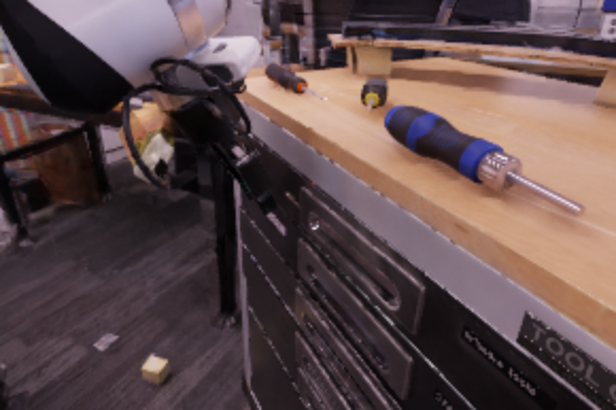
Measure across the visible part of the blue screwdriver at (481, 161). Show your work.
Actual size ≈ 17.2 cm
Opposite edges: (386, 114), (583, 212)
Size in the image = √((583 - 386)² + (212 - 114)²) = 220 px
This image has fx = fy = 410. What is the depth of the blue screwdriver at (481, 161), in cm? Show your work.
Distance = focal length · actual size / size in the image = 410 · 17.2 / 220 = 32.1 cm
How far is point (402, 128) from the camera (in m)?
0.365
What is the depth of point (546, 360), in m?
0.231
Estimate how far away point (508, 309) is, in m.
0.251
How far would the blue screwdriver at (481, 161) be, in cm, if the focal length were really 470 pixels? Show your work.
Distance = focal length · actual size / size in the image = 470 · 17.2 / 220 = 36.7 cm
